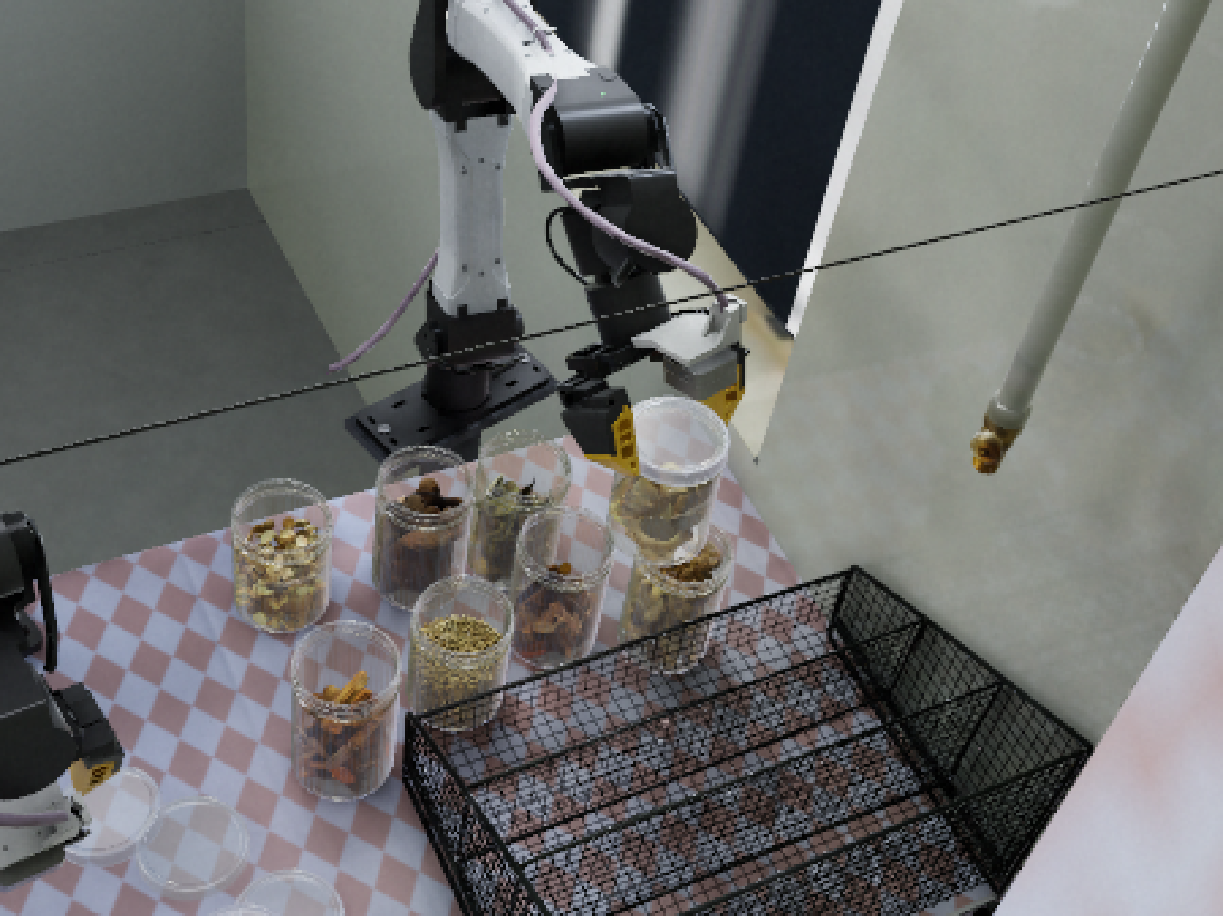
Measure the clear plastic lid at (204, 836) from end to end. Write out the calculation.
True span ≈ 8.6 cm
Edge pixels: (169, 899), (225, 802)
Span in pixels = sqrt((225 - 169)^2 + (899 - 802)^2) = 112 px
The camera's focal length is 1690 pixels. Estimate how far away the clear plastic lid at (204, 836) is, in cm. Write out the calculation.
Distance from the camera = focal length * true span / span in pixels = 1690 * 8.6 / 112 = 129.8 cm
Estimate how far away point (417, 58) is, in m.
1.434
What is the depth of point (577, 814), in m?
1.361
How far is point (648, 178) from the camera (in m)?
1.165
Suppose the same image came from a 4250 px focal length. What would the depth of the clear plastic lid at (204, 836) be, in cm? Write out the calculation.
Distance from the camera = focal length * true span / span in pixels = 4250 * 8.6 / 112 = 326.3 cm
